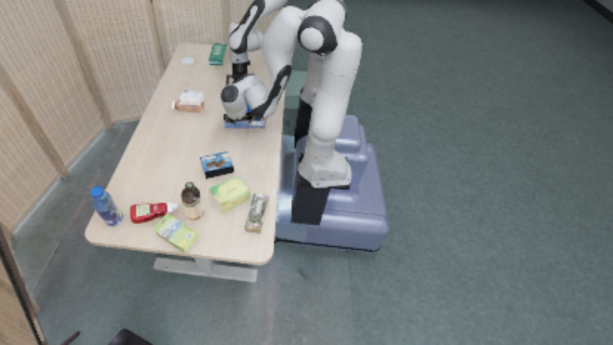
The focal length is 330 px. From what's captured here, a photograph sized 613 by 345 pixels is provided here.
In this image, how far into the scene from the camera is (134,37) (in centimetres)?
196.7

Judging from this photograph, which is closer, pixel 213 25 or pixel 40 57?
pixel 40 57

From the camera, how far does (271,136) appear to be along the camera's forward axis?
1577mm

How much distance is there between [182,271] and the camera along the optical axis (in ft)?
6.024

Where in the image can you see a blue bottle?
(101, 205)

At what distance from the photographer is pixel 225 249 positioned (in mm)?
1199

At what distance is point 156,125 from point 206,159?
39.0cm

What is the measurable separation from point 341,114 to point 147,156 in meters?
0.875

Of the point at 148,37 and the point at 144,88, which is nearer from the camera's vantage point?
the point at 148,37

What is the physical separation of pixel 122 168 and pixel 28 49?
38.59 inches

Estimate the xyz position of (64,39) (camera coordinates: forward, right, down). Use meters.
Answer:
(1.740, -1.467, -0.803)

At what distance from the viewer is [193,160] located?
1.424 m

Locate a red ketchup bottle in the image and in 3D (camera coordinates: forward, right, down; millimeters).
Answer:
[147,213], at (1185, -601, 156)

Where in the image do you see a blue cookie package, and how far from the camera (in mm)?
(215, 169), 1341 mm

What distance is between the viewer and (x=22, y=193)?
1.768 m

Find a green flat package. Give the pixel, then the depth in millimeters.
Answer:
[172,230], 1172 millimeters

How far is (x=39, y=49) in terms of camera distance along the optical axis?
159.9cm

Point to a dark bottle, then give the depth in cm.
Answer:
(193, 200), 114.2 cm

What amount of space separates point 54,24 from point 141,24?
0.495 meters

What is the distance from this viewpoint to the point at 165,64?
2.200 metres

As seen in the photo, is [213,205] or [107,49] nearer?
[213,205]

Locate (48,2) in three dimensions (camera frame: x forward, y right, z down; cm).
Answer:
(156.5, -143.7, -94.4)

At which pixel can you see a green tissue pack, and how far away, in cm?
(239, 194), 126.3 cm
